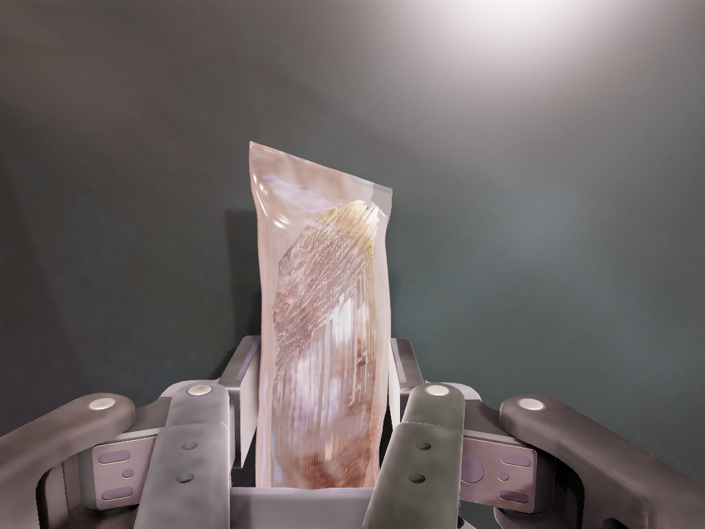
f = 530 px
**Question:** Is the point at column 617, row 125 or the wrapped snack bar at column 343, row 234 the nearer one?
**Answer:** the wrapped snack bar at column 343, row 234

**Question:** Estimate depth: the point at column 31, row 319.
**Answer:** 182 mm

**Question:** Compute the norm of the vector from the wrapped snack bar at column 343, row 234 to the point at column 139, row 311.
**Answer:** 85 mm

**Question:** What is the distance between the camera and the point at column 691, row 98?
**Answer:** 173 mm

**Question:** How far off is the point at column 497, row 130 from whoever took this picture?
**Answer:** 174 mm

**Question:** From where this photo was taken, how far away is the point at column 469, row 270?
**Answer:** 182 mm

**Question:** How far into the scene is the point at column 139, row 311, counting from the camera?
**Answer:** 182 mm

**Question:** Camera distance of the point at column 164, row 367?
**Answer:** 186 mm

